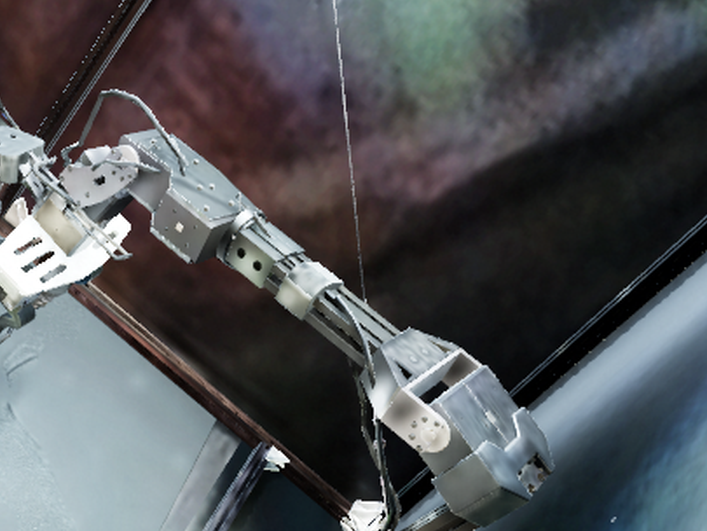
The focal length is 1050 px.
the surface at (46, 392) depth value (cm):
112.4
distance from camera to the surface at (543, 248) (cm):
111.8
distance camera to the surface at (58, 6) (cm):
114.2
